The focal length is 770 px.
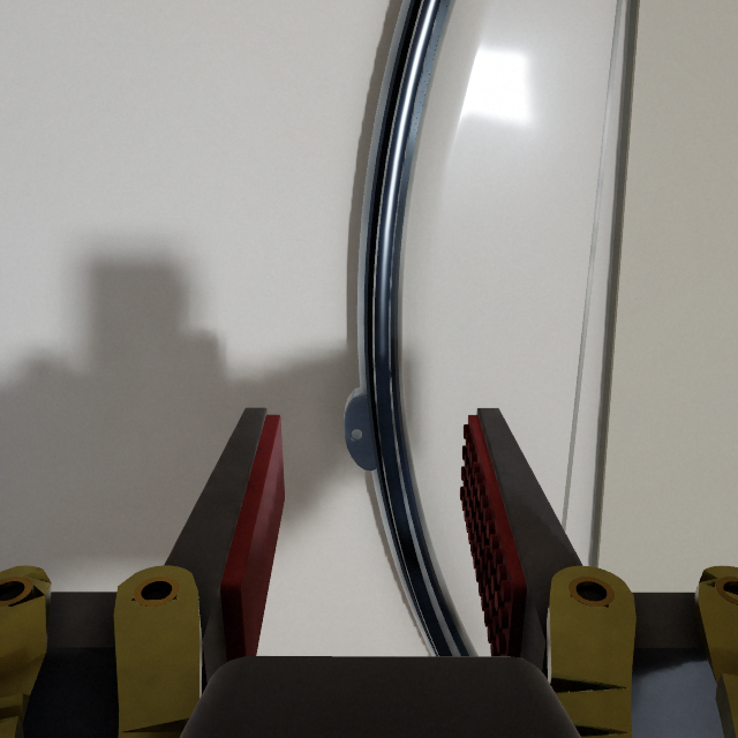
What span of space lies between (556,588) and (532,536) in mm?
19

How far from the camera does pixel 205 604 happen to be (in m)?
0.107

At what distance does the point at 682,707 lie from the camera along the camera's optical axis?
0.103 meters

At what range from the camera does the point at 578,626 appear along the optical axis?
0.096 m

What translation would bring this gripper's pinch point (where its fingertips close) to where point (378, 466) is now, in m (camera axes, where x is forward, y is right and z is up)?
(0.074, 0.002, -0.011)

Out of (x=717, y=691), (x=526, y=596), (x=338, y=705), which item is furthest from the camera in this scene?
(x=526, y=596)

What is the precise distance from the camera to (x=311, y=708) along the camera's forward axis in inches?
1.76

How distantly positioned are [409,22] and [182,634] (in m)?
0.166

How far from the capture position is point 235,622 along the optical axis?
114 millimetres

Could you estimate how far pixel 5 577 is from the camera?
0.345 ft

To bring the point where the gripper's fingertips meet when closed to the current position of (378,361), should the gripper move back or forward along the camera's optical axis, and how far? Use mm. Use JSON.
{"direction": "forward", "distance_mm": 52}

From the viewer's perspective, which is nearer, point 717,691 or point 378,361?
point 717,691

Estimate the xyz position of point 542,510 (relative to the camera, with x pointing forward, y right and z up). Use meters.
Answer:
(0.128, 0.029, -0.024)

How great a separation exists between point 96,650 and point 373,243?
0.471ft

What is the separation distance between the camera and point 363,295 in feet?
0.733

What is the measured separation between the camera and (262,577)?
13.5 centimetres

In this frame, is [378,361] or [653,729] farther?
[378,361]

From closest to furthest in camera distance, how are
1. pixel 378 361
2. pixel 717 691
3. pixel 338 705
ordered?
pixel 338 705, pixel 717 691, pixel 378 361

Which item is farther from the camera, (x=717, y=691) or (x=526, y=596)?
(x=526, y=596)

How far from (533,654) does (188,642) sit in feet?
0.156

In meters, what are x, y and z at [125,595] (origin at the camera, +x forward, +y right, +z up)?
(0.101, -0.032, -0.030)

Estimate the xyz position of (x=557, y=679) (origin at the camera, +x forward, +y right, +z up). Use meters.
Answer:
(0.089, 0.022, -0.036)

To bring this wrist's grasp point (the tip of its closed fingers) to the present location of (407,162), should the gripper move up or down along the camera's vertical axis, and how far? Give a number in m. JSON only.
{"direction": "up", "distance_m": 0.077}

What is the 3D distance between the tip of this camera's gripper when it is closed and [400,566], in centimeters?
9.7

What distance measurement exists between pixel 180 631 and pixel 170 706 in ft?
0.038

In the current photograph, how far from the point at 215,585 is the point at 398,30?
0.508 feet

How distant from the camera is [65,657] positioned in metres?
0.100
